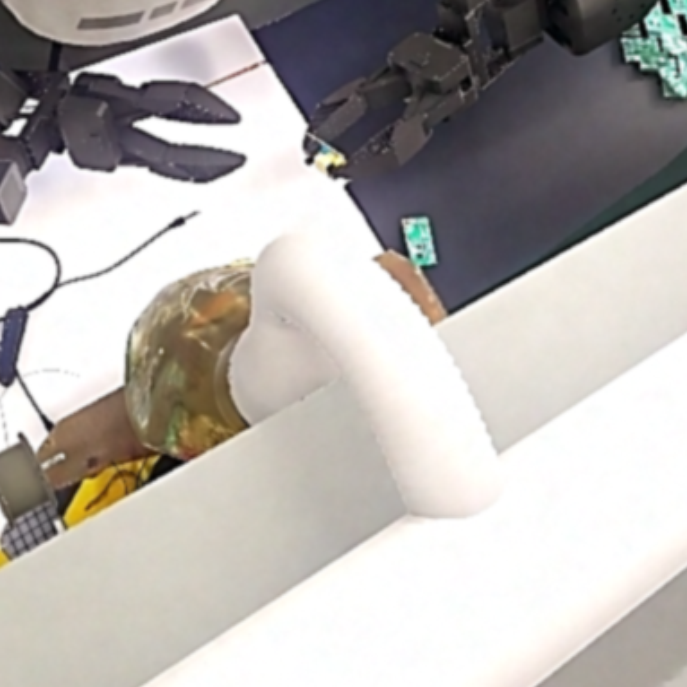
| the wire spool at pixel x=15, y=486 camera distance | 23 inches |
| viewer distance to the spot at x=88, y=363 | 40 inches |
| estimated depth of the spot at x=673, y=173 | 53 inches |
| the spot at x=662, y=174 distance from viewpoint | 53 inches |
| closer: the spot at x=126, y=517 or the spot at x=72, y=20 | the spot at x=126, y=517 |
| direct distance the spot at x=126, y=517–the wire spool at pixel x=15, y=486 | 3 inches |
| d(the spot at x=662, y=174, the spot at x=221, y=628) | 40 inches |
